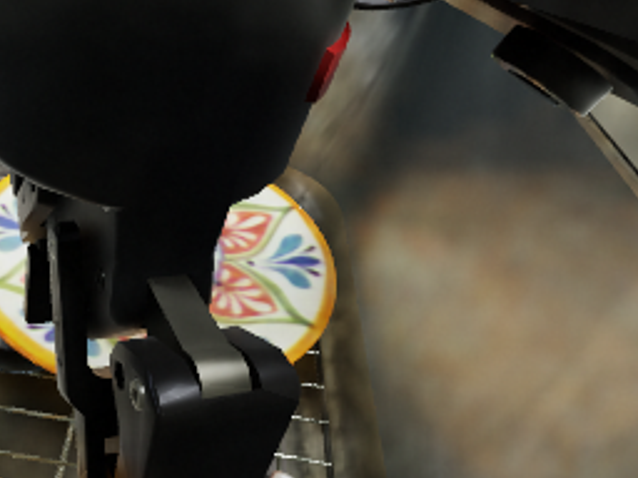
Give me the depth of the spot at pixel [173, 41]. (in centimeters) The spot at pixel [173, 41] sits about 8.4 centimetres away.
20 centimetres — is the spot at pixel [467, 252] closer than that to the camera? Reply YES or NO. NO
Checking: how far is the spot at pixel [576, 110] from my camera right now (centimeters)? 13.4 centimetres, roughly.
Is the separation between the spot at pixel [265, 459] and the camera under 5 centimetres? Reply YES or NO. NO
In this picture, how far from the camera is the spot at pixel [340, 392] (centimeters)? It's about 38.8 centimetres away.
